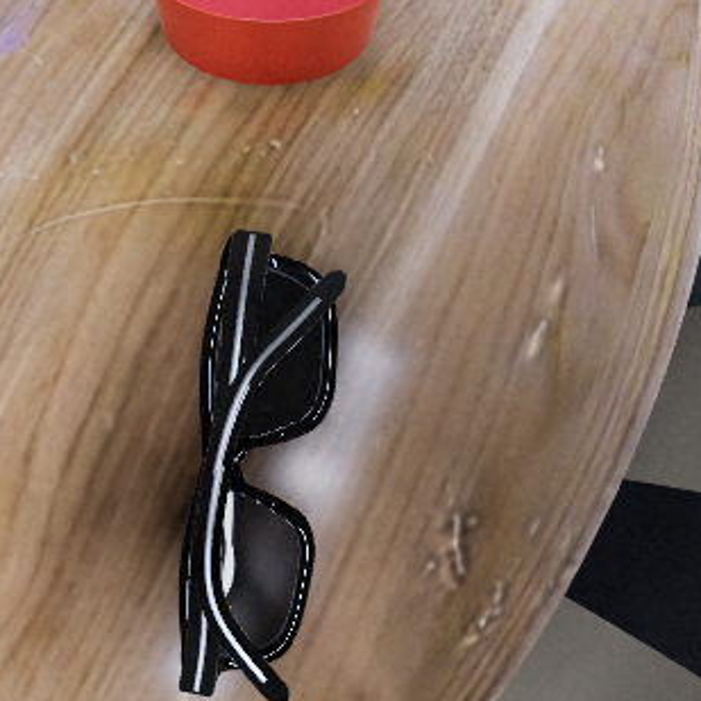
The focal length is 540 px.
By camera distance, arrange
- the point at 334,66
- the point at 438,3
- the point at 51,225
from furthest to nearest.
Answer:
the point at 438,3 > the point at 334,66 > the point at 51,225

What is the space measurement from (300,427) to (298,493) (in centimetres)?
2.3

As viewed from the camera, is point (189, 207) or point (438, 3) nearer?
point (189, 207)

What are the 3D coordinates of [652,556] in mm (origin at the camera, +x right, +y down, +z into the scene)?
(285, 165, 417)

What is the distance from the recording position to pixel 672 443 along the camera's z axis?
3.888 feet

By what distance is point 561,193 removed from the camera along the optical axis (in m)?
0.205

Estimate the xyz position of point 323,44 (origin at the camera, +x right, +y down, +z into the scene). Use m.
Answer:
(-0.004, -0.110, 0.172)

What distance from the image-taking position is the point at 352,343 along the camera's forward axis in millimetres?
180

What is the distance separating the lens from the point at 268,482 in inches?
6.66

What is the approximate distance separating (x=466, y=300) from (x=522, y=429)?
50 mm

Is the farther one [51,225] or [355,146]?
[355,146]

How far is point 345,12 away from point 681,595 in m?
0.450

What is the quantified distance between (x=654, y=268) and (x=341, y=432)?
0.154 m

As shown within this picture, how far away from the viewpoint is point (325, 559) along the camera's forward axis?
16.9cm

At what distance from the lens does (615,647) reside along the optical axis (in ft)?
3.582

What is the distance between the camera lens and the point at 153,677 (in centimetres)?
15.2

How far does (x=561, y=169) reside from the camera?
0.678ft

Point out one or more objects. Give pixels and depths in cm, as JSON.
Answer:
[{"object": "black glasses", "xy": [246, 577], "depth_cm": 16.1}]
